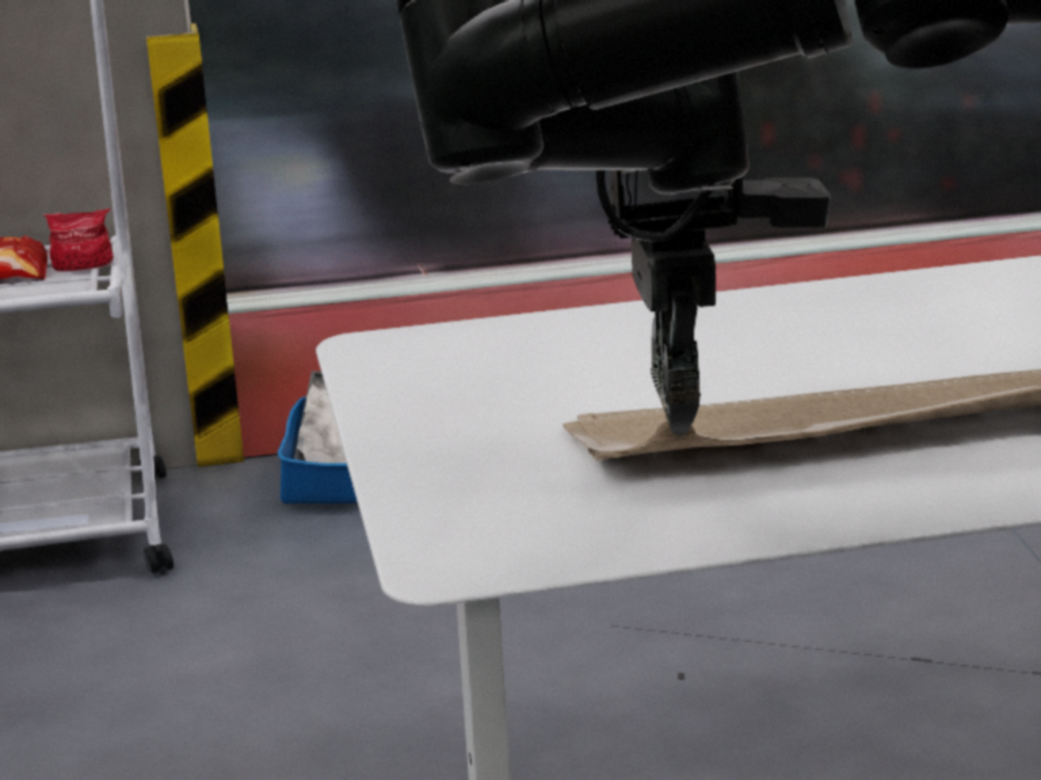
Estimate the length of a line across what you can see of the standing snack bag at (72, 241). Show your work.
Actual span ≈ 9.6 cm
Opposite edges: (50, 243), (109, 238)
Span in the image = √((109 - 50)² + (243 - 238)²) = 59 px
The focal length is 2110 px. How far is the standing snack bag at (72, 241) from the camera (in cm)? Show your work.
Distance from the camera = focal length · actual span / span in the image = 2110 · 9.6 / 59 = 343.3 cm
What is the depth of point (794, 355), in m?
2.066
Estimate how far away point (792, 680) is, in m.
3.032
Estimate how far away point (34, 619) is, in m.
3.330
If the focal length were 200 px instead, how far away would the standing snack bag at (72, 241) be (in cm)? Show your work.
Distance from the camera = focal length · actual span / span in the image = 200 · 9.6 / 59 = 32.5 cm
